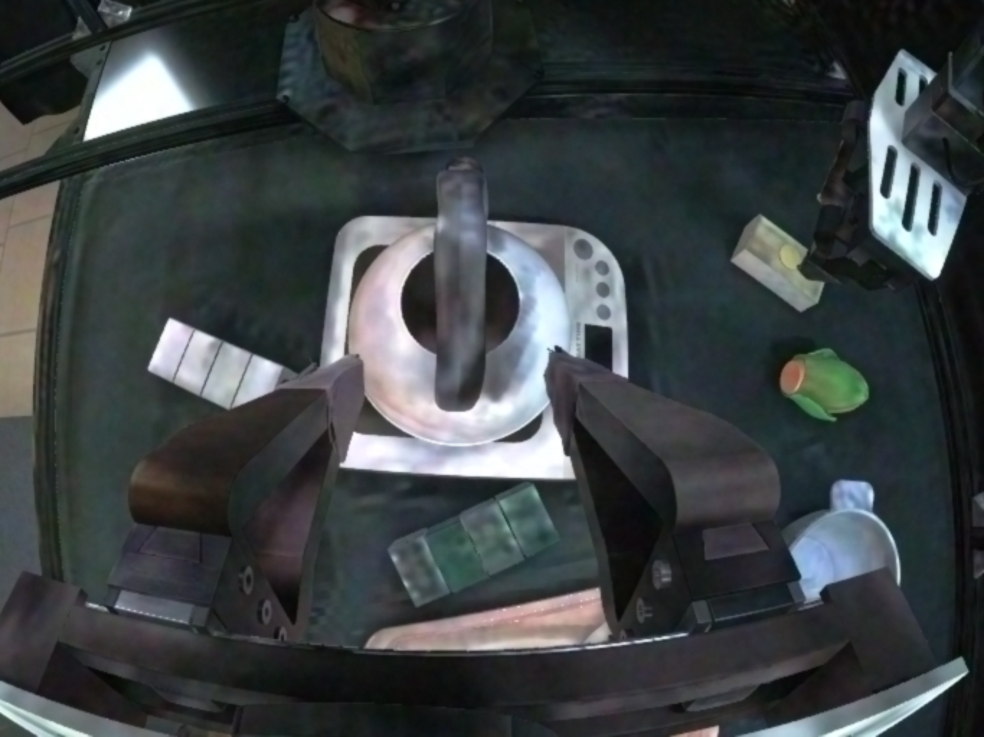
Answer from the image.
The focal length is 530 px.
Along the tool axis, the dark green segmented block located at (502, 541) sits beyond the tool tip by 54 millimeters.
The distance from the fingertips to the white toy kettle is 48 millimeters.
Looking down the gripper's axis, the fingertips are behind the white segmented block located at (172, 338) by 135 millimeters.
